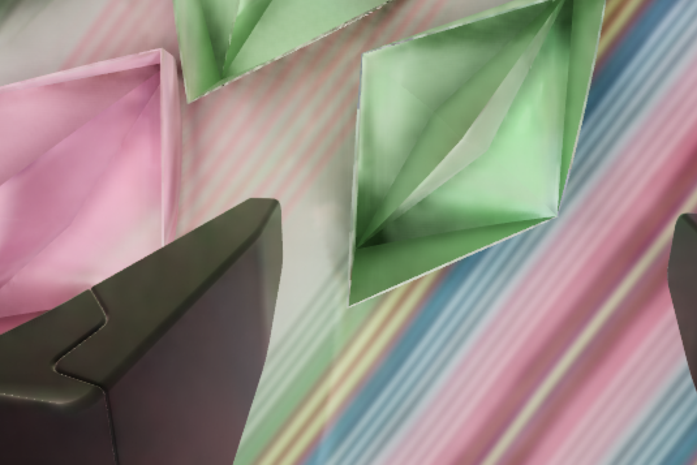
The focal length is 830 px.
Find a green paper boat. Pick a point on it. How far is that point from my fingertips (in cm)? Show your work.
Where the fingertips would meet: at (473, 243), depth ≈ 11.2 cm
Green paper boat: at (429, 110), depth ≈ 15.0 cm
Ahead = object depth - fingertip depth = 15.0 - 11.2 = 3.8 cm
Right of the fingertips ≈ -0.3 cm
Down from the fingertips ≈ -2.0 cm
Distance = √(ahead² + right² + down²) = √(3.8² + (-0.3)² + (-2.0)²) = 4.3 cm
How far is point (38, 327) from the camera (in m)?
0.070
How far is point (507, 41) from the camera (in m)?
0.149
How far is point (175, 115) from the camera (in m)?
0.143
